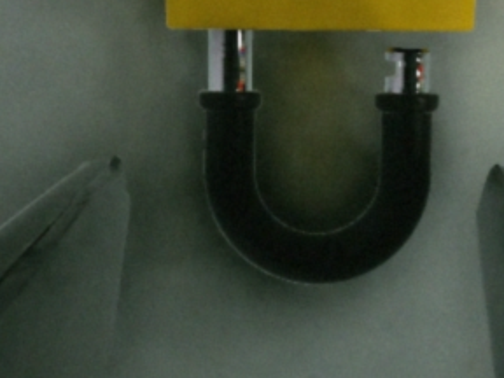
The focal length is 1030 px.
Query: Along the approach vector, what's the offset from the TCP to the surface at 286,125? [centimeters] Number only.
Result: 1.6
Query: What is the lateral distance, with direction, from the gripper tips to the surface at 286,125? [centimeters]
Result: 0.2 to the left
